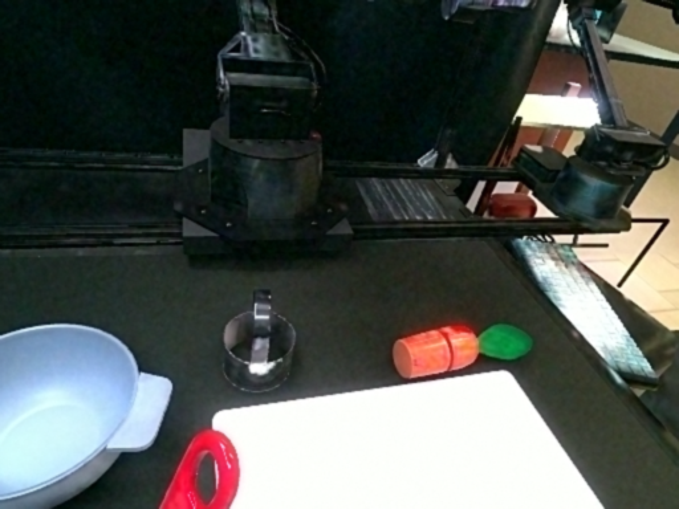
Question: distance from camera to the metal container at <247, 378> (inches)? Tell me briefly.
Answer: 13.6 inches.

Question: Is it the toy carrot at <464, 342> or the red utensil at <220, 443> that's farther from the camera? Answer in a sentence.
Answer: The toy carrot is further away.

Question: How far off is the red utensil at <220, 443> from the metal container at <247, 378> (inches)? Tell me briefly.
Answer: roughly 8.7 inches

Question: Find the distance between pixel <507, 387> and the camera. Use inches. Tell me briefly.
Answer: Approximately 15.6 inches.

